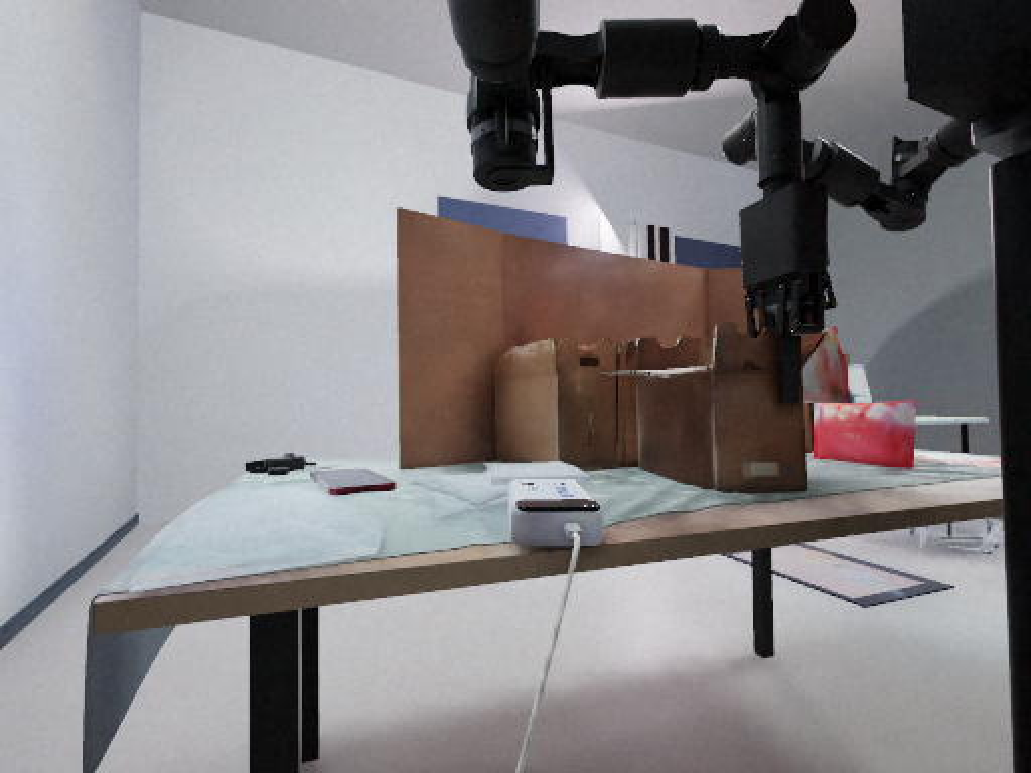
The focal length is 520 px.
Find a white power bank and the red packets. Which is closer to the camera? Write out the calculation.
White power bank: at (530, 518), depth ≈ 37.4 cm
Red packets: at (850, 439), depth ≈ 81.8 cm
Depths: 37.4 < 81.8
Closer: white power bank
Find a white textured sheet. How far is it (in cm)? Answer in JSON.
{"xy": [542, 470], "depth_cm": 56.0}
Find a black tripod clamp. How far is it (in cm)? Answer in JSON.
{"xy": [274, 468], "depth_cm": 78.5}
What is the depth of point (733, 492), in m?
0.570
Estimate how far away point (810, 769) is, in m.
0.875
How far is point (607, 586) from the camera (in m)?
1.745
